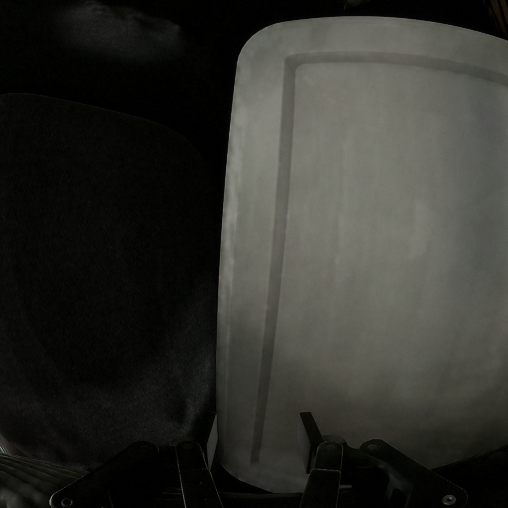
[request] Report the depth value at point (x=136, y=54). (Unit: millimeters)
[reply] 193 mm
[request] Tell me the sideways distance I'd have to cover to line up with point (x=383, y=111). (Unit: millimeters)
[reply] right 106 mm
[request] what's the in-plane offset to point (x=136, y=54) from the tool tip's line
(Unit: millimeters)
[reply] left 125 mm, up 317 mm
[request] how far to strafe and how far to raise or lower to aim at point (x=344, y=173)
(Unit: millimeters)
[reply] right 72 mm, up 177 mm
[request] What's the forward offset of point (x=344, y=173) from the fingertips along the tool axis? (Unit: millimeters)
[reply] 41 mm
